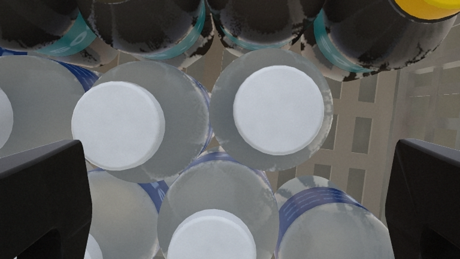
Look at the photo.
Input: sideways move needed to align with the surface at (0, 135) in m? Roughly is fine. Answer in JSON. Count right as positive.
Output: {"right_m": -0.08}
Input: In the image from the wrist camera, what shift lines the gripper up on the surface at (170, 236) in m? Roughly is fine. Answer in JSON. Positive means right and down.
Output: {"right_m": -0.02, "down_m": 0.08}
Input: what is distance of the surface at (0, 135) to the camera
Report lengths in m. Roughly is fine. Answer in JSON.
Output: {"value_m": 0.17}
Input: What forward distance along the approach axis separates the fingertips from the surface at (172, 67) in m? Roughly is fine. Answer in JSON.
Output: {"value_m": 0.14}
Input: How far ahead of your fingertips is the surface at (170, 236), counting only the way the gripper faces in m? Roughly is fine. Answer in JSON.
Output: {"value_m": 0.08}
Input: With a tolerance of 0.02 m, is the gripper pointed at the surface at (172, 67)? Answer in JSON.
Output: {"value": false}
